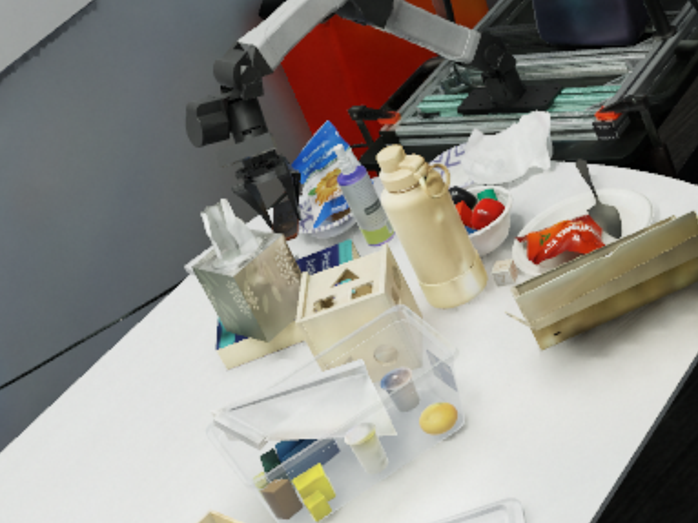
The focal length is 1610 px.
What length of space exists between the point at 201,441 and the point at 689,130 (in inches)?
86.05

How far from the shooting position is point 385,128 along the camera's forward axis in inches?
117.05

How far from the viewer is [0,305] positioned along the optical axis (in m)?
3.902

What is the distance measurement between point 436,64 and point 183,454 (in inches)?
42.00

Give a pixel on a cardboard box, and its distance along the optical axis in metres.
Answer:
(624, 272), 2.103 metres

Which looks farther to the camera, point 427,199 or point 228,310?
point 228,310

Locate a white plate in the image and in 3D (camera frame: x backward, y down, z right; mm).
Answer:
(638,206), at (-2432, -83, 438)

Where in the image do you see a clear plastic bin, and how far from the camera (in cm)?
(410, 423), 212.7 cm

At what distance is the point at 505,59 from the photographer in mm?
2786

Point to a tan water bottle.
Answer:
[434,265]

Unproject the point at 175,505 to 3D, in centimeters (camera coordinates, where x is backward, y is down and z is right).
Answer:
(-230.8, 34.9, -24.7)

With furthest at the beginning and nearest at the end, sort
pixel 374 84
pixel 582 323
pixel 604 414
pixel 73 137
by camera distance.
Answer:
pixel 374 84
pixel 73 137
pixel 582 323
pixel 604 414

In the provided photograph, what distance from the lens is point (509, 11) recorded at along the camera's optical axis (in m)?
3.228

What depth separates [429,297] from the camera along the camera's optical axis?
2446 millimetres

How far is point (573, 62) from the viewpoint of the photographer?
2.885 m

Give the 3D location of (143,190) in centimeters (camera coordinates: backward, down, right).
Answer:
(-419.5, -18.4, -53.4)

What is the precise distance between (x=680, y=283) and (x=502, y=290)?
11.84 inches

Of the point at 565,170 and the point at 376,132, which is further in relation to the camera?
the point at 376,132

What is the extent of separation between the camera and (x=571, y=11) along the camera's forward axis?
2909 millimetres

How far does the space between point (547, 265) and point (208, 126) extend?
56.7cm

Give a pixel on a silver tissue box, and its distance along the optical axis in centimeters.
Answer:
[241,285], 244.6 centimeters

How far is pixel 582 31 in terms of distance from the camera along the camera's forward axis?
9.597 feet
